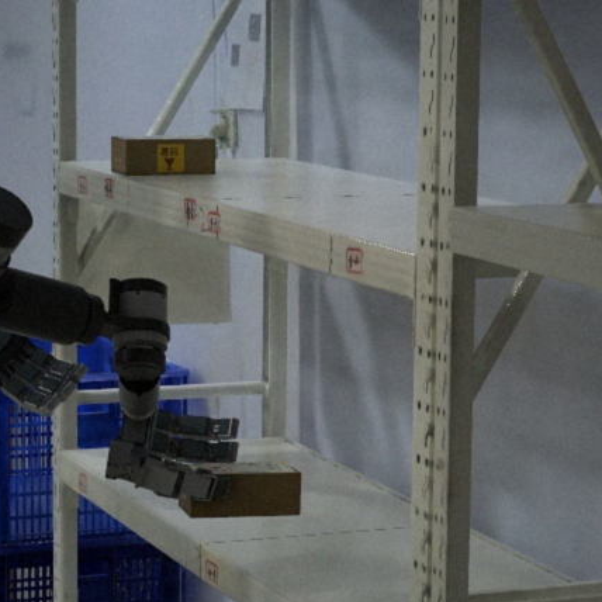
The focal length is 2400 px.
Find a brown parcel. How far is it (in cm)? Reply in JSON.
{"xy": [139, 155], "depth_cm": 363.4}
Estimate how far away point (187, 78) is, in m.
3.99
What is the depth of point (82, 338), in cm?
278.7
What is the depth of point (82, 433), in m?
4.55
